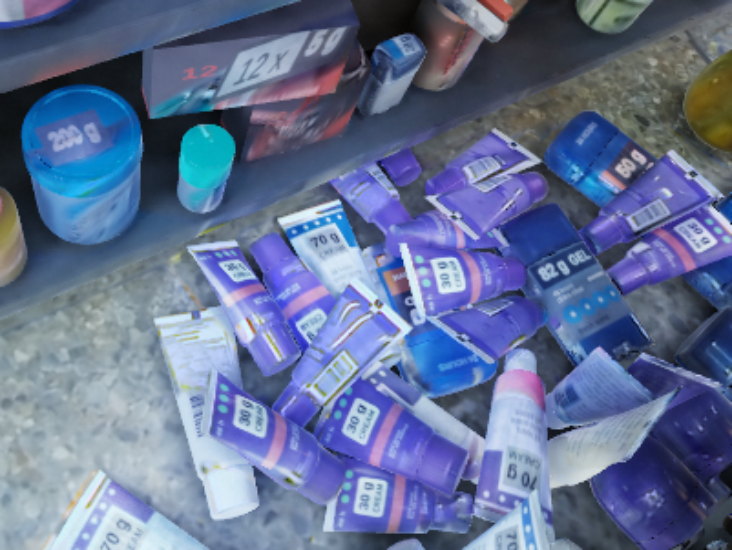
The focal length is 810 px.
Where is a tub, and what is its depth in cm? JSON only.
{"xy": [114, 212], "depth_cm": 44.7}
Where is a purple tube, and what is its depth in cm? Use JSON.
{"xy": [665, 190], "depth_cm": 58.1}
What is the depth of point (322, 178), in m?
0.529
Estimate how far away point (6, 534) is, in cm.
45.8
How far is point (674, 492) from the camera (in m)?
0.483
